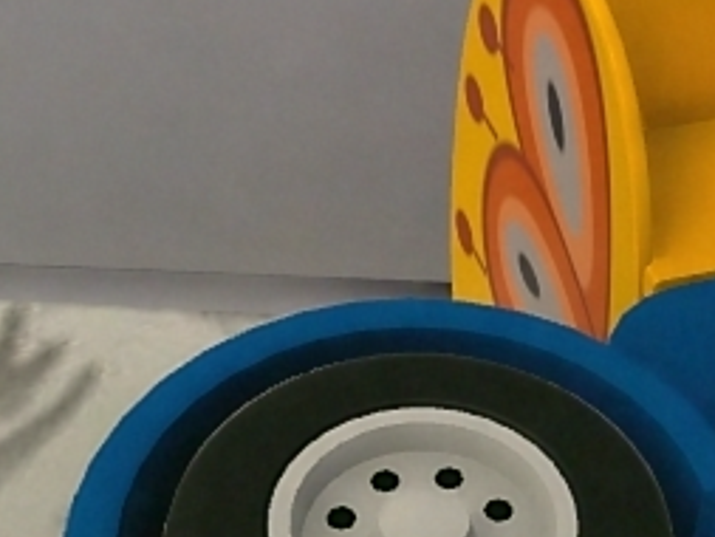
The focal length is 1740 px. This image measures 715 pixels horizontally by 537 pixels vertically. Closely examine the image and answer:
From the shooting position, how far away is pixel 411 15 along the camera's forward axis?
0.242 metres

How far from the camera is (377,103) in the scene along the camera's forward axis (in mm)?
252

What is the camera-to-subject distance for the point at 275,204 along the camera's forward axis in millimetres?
264

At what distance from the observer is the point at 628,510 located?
0.092 metres

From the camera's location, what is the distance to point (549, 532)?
9.3cm

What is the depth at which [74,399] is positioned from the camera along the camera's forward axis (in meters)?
0.185

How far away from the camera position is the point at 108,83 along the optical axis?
0.832 feet

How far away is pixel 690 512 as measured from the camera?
0.319 feet
